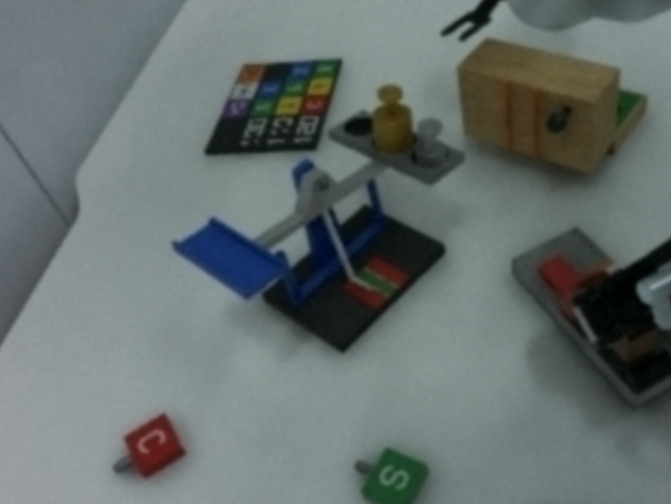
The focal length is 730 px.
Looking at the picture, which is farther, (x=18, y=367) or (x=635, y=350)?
(x=18, y=367)

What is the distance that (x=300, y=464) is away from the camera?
0.382m

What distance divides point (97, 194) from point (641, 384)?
42.0 centimetres

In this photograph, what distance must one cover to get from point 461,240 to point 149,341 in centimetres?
20.5

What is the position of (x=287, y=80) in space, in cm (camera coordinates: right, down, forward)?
(-3.9, -14.5, 63.1)

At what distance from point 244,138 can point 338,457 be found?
292mm

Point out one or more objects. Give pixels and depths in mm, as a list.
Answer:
- chart (269, 119): 596 mm
- brass weight (383, 121): 432 mm
- case (508, 82): 454 mm
- balance (353, 274): 445 mm

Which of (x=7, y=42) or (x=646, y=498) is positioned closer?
(x=646, y=498)

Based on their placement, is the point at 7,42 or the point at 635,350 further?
the point at 7,42

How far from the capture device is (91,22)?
63.3 cm

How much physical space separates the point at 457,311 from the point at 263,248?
0.122 meters

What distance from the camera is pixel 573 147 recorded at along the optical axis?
0.455m

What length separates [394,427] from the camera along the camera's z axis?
0.384 meters

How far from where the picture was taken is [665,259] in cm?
25.3

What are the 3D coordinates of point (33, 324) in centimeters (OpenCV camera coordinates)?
(-19.2, 4.7, 49.8)

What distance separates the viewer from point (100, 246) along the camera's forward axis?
53.8 cm

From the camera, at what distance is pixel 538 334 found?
1.320ft

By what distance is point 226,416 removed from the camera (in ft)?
1.356
